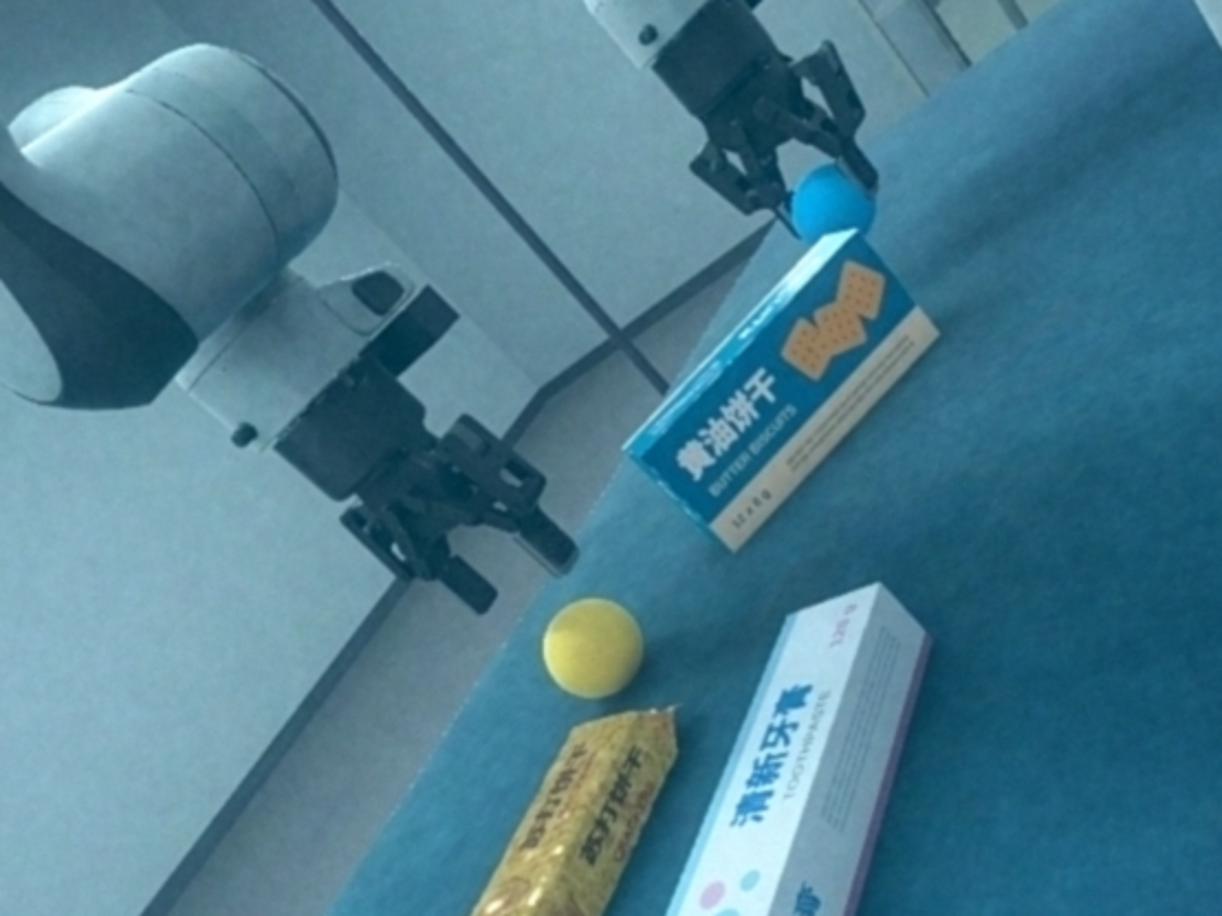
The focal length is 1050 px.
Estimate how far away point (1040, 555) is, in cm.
45.3
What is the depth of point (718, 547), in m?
0.716
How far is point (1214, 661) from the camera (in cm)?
34.6
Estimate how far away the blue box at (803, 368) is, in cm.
68.4
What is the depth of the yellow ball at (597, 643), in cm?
64.5
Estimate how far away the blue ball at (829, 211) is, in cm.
72.8
